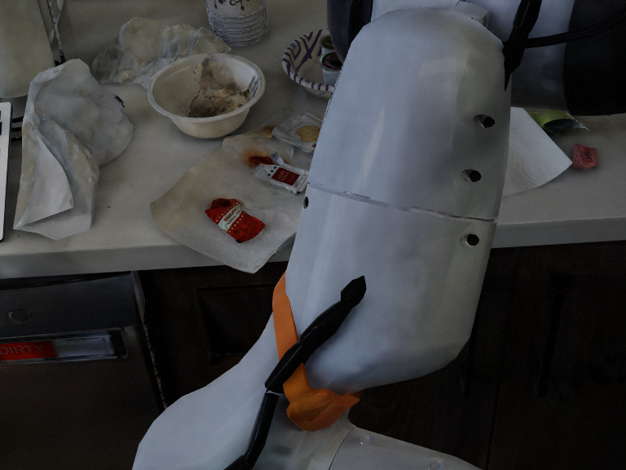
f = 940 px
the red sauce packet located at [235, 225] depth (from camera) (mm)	1122
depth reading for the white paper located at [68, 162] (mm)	1161
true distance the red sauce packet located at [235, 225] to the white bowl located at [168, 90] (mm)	264
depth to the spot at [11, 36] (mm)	1214
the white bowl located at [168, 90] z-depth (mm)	1281
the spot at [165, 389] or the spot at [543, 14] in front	spot at [543, 14]
